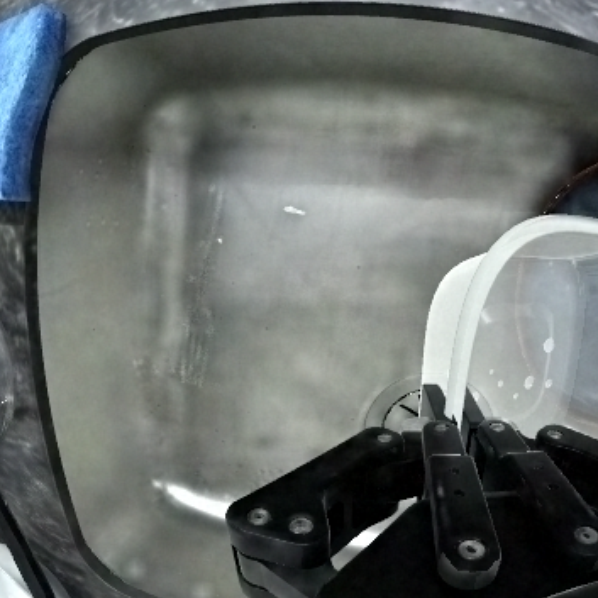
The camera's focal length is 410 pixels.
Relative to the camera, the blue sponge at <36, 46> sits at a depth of seventeen centimetres.
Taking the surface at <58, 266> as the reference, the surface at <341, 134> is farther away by four centimetres.
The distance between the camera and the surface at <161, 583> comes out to twenty-eight centimetres.
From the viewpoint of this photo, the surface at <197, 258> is thirty-four centimetres away.
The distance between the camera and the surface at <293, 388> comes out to thirty-five centimetres.
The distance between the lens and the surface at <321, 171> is thirty centimetres.
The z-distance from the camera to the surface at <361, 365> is thirty-two centimetres.
